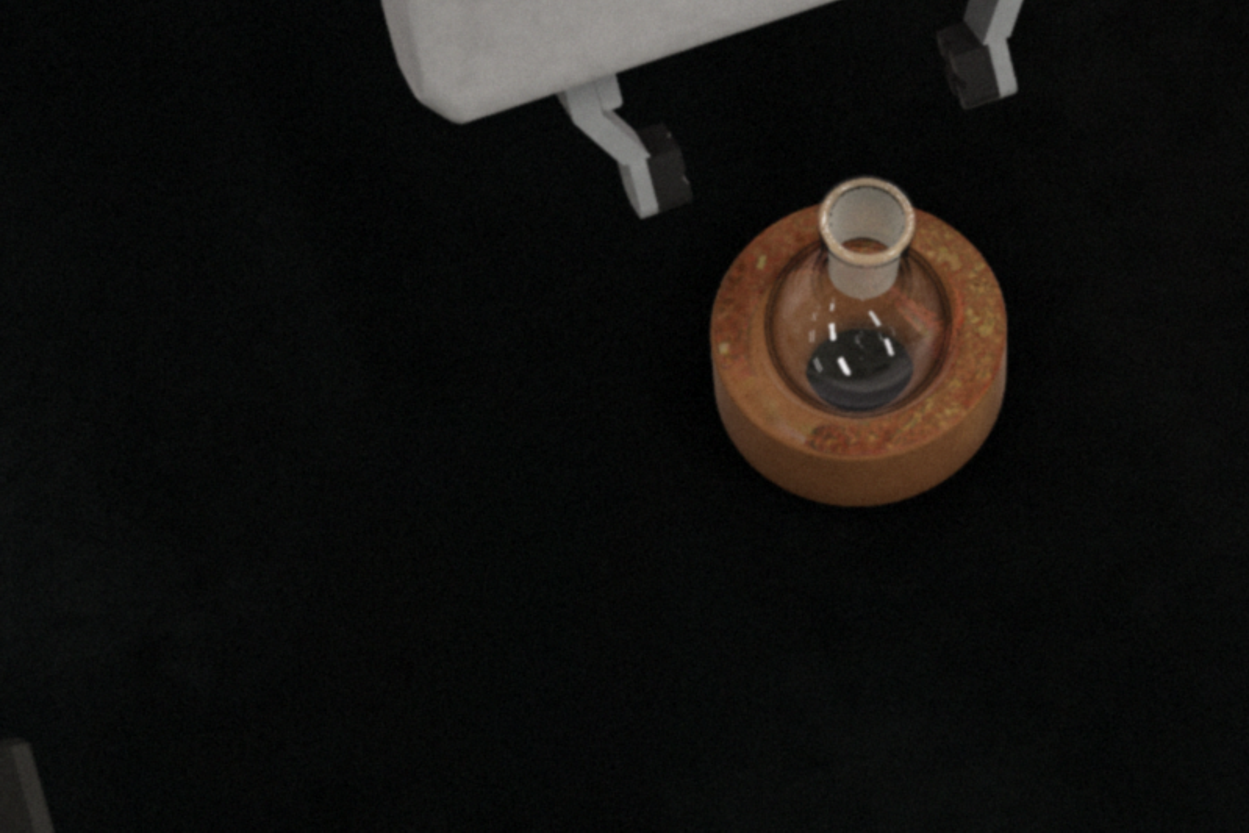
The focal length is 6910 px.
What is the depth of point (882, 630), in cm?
182.7
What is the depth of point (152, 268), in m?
1.880
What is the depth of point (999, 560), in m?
1.837
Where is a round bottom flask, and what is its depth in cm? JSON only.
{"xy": [860, 357], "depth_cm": 181.3}
